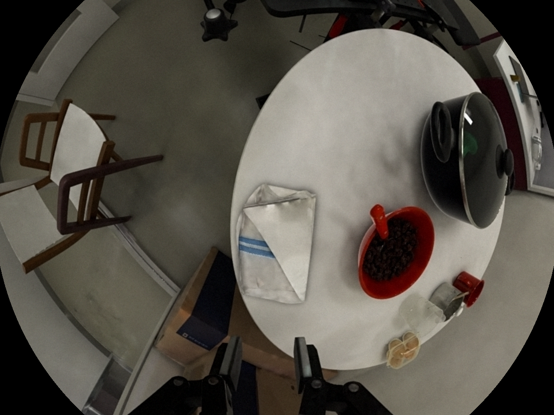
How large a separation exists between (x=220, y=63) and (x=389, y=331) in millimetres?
1372

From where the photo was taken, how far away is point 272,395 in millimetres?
501

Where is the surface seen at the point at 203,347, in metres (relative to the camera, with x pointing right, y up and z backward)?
(-0.280, -0.532, -0.569)

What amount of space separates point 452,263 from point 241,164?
0.562 metres

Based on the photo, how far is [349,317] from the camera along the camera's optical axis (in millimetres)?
342

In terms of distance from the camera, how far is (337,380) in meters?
0.669

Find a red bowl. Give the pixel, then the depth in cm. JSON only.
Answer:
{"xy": [424, 228], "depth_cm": 26.8}

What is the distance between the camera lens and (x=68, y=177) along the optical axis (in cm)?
34.0

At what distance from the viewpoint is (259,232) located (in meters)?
0.272

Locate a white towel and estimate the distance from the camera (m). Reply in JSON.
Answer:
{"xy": [285, 270], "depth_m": 0.290}

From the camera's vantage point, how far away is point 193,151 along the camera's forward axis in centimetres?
94.9

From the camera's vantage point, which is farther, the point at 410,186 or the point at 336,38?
the point at 410,186

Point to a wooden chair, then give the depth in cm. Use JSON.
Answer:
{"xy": [71, 169], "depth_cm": 52.8}

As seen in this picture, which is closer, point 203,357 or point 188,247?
point 203,357

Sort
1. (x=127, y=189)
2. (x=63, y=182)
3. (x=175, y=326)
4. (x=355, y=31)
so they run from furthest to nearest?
(x=127, y=189), (x=175, y=326), (x=63, y=182), (x=355, y=31)

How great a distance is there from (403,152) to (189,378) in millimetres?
959

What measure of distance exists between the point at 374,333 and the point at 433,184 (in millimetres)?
366

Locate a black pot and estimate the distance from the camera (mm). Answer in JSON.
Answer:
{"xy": [442, 149], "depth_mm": 173}

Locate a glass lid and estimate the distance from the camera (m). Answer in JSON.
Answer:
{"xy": [480, 184], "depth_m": 0.176}

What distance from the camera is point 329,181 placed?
0.918 feet

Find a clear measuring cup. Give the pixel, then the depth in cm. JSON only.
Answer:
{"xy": [418, 312], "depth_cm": 29.3}

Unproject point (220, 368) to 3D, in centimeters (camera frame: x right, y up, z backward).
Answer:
(-3.3, -9.3, -8.3)

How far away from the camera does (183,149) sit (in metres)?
0.941
